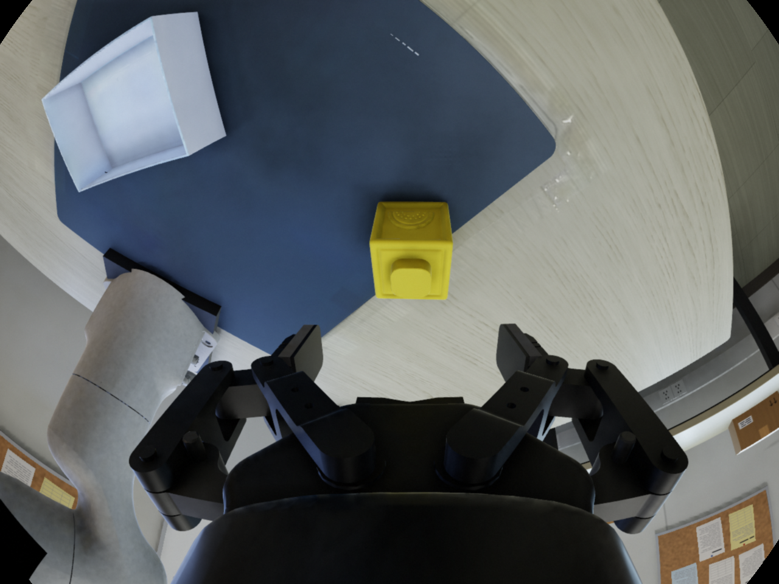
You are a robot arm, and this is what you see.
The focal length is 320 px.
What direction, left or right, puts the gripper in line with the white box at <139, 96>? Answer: I'd say left.
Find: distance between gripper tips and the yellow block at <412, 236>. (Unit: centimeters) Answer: About 7.4 centimeters from the yellow block at <412, 236>.
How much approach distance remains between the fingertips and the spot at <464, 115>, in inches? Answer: Still 2.4 inches.
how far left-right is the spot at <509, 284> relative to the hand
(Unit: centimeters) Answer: 9.4 centimeters right to line up with the spot at <509, 284>.
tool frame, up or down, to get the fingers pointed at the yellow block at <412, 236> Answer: For pointing at the yellow block at <412, 236>, the required vertical shift in the gripper frame is up.
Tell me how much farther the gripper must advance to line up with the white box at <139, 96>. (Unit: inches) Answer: Estimated 1.6 inches.
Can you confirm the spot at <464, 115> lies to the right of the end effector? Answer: yes
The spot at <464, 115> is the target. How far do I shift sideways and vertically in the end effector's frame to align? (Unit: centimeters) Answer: To center the spot at <464, 115> on the tool axis, the gripper moves 3.4 centimeters right and 12.4 centimeters up.
